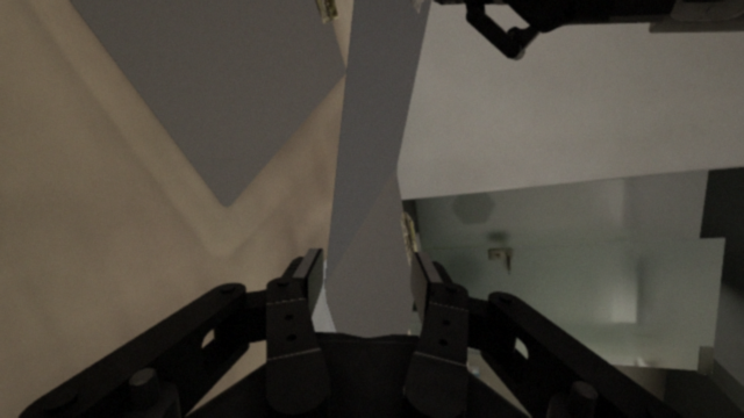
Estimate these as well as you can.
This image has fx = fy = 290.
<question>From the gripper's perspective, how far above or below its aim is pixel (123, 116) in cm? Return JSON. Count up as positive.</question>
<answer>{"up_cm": 7.8}</answer>
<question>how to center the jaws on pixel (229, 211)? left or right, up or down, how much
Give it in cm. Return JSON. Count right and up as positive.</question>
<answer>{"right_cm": -9.4, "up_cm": 2.0}</answer>
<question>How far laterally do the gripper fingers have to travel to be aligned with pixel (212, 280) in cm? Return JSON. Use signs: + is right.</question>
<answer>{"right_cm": -9.6}</answer>
